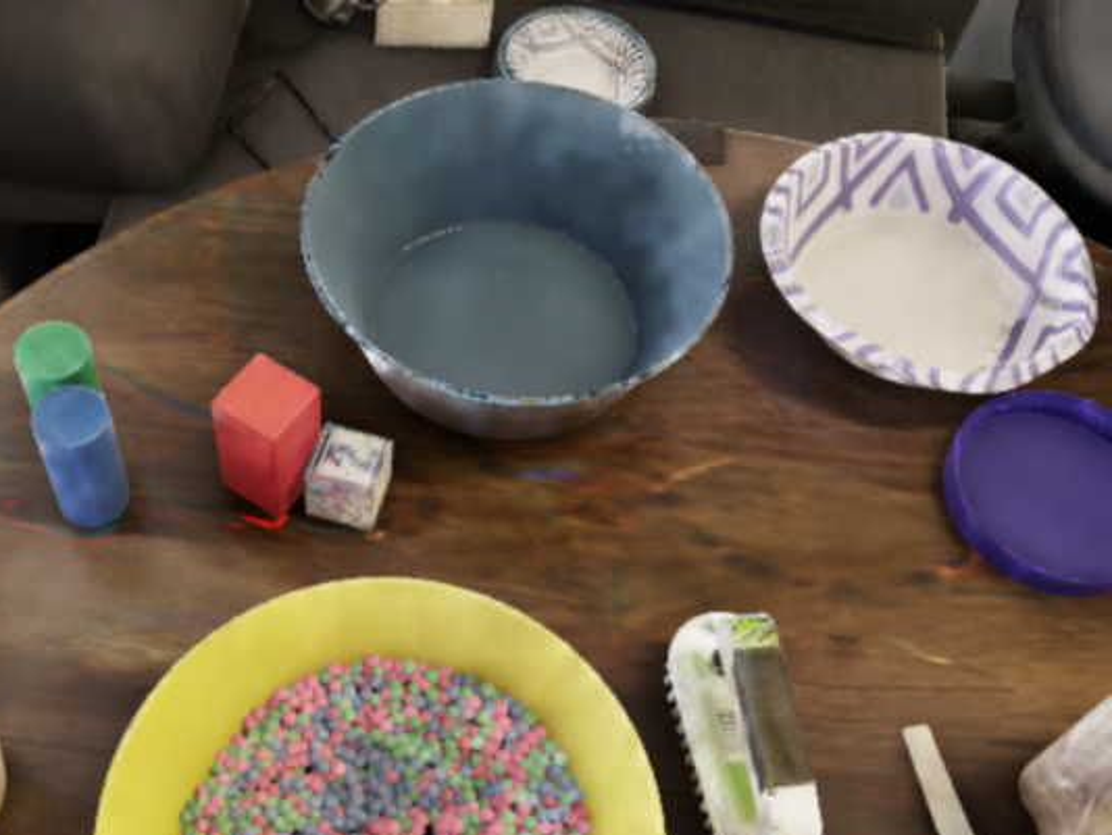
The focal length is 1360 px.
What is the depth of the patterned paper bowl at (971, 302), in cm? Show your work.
True size ≈ 14.8 cm
Edge pixels: (760, 234), (1097, 290)
Size in the image = √((1097 - 760)² + (290 - 234)²) = 342 px
Depth = focal length · true size / size in the image = 1360 · 14.8 / 342 = 58.9 cm
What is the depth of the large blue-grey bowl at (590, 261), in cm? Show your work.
True size ≈ 15.9 cm
Edge pixels: (408, 96), (628, 390)
Size in the image = √((628 - 408)² + (390 - 96)²) = 367 px
Depth = focal length · true size / size in the image = 1360 · 15.9 / 367 = 58.9 cm
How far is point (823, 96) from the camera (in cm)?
164.5
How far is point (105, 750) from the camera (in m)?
0.497
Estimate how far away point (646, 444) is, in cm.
58.1
